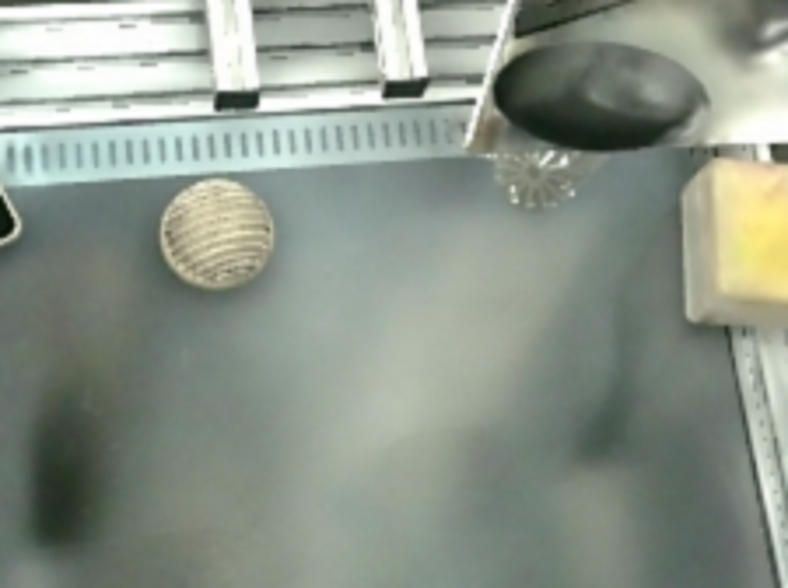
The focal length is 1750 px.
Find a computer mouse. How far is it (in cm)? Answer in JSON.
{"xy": [628, 99], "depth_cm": 85.5}
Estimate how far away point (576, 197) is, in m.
1.24
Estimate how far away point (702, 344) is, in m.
1.22
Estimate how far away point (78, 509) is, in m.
1.09
